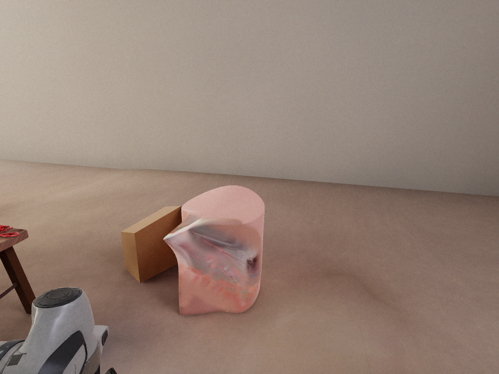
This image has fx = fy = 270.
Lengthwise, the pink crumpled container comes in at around 486 mm.
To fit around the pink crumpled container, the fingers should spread 292 mm.
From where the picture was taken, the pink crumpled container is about 850 mm away.
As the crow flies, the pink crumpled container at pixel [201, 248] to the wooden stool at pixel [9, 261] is 584 mm.
